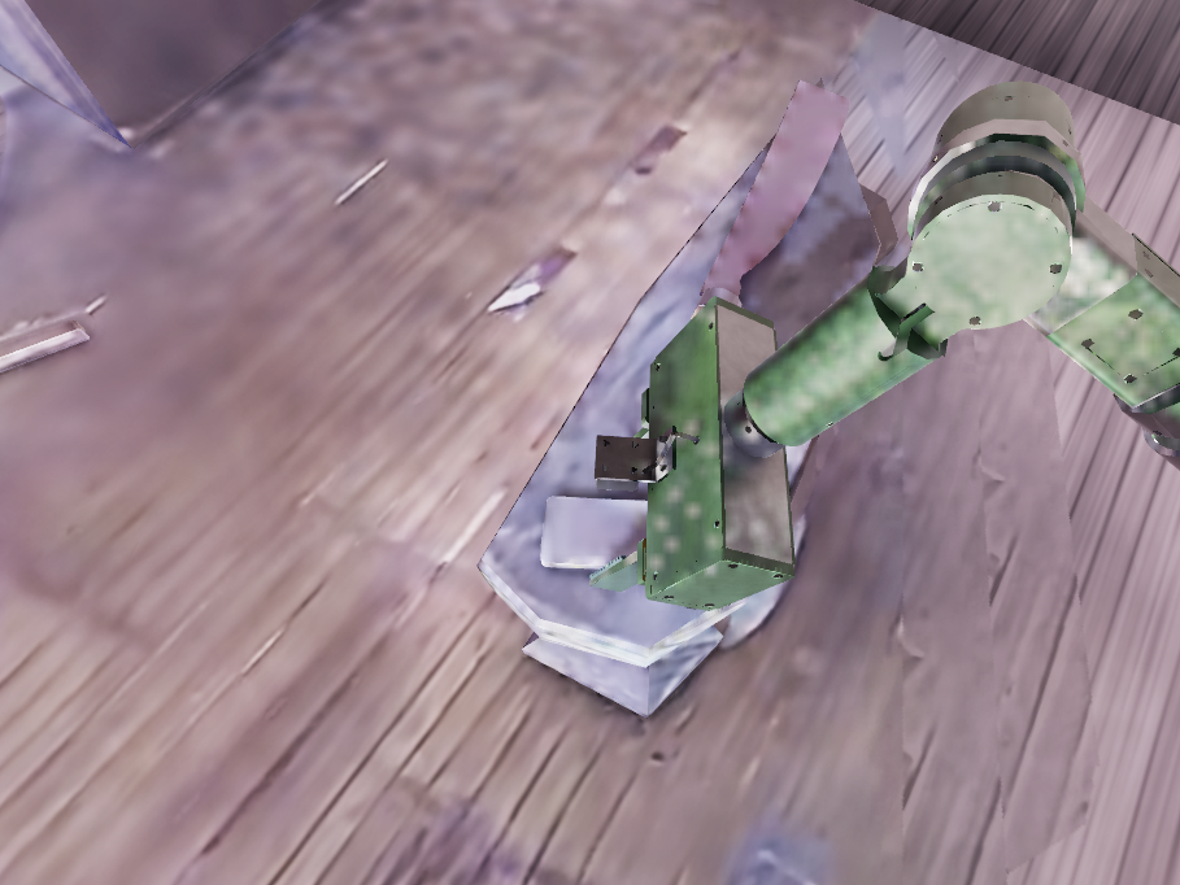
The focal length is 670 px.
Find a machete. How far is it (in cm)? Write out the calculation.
Position in the image: (814, 117)
Edges: (746, 198), (794, 220)
Span in the image = √((794 - 746)² + (220 - 198)²) = 53 px
True span ≈ 5.0 cm
Distance from the camera = focal length · true span / span in the image = 670 · 5.0 / 53 = 63.2 cm
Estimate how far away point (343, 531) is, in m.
0.588
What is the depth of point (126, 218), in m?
0.739
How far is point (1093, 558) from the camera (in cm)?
60.3
